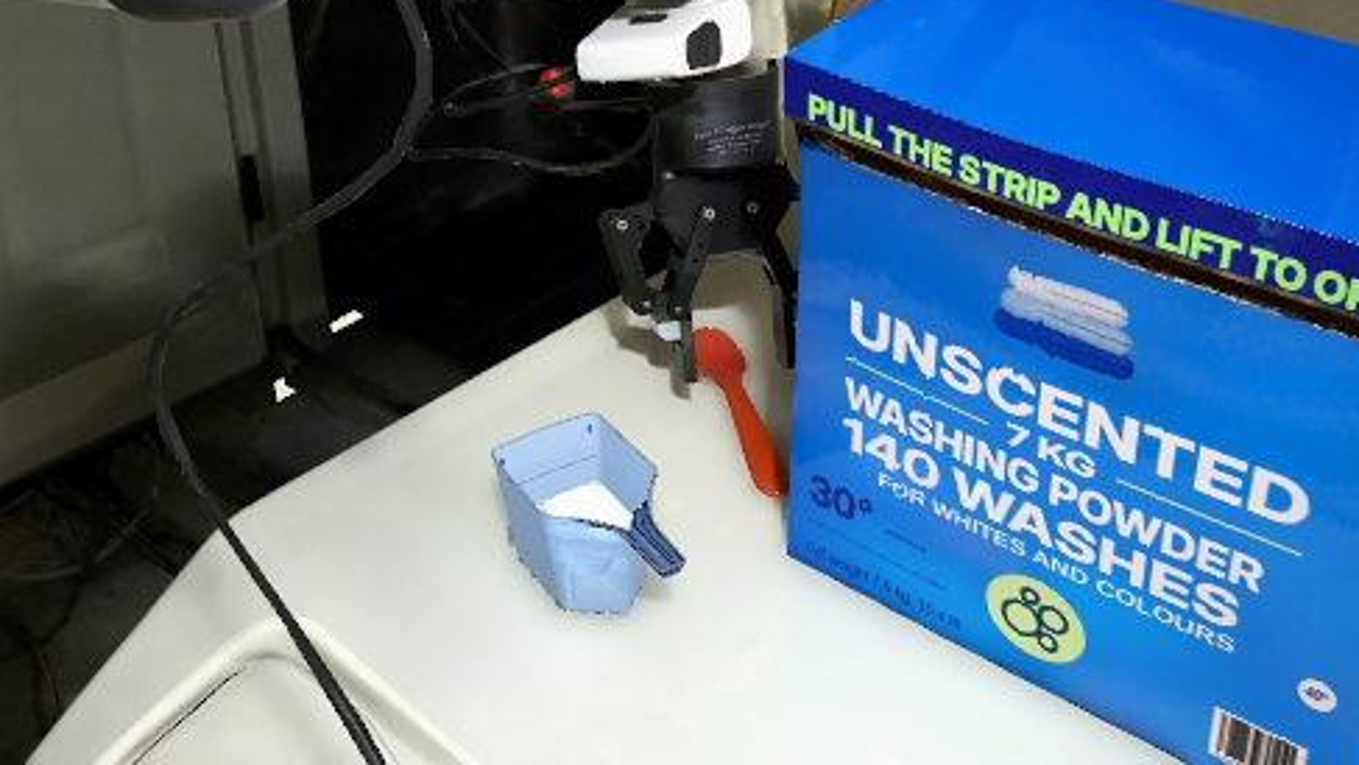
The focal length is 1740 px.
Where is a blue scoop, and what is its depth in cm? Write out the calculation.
Location: (595, 506)
Opposite edges: (558, 422), (620, 614)
Apparent size = √((620 - 558)² + (614 - 422)²) = 202 px
True size ≈ 10.5 cm
Distance from the camera = focal length · true size / apparent size = 1740 · 10.5 / 202 = 90.4 cm
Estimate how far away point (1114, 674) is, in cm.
78.1
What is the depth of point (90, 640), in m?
2.190
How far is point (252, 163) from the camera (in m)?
2.260
